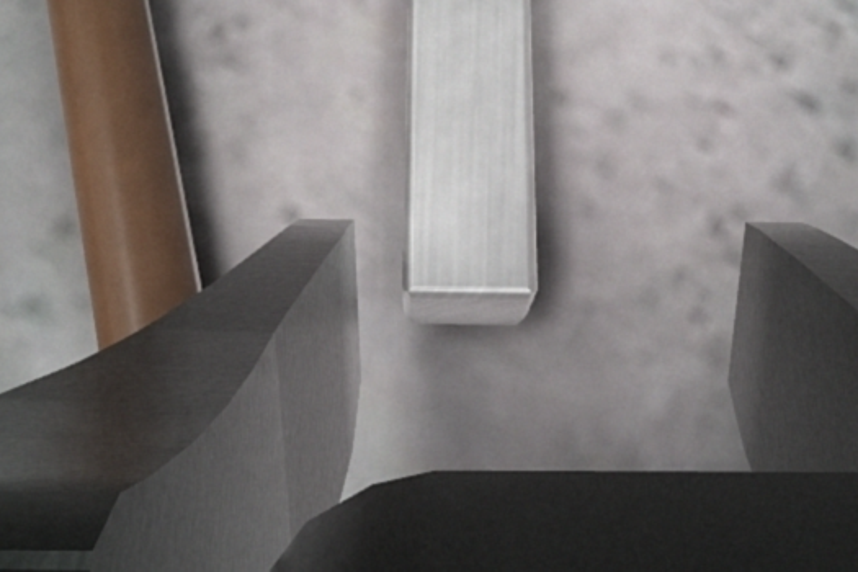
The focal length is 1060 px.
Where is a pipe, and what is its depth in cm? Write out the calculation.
Pixel: (90, 75)
Endpoints: (57, 69), (158, 54)
Size in the image = sqrt((158 - 57)**2 + (69 - 54)**2) = 102 px
Actual size ~ 1.5 cm
Distance from the camera = focal length * actual size / size in the image = 1060 * 1.5 / 102 = 15.6 cm
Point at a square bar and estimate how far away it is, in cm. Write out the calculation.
Pixel: (458, 147)
Endpoints: (407, 56), (531, 56)
Size in the image = 531 - 407 = 124 px
Actual size ~ 1.8 cm
Distance from the camera = focal length * actual size / size in the image = 1060 * 1.8 / 124 = 15.4 cm
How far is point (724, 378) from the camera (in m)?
0.155
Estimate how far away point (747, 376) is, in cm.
11.2
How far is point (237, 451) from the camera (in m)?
0.068
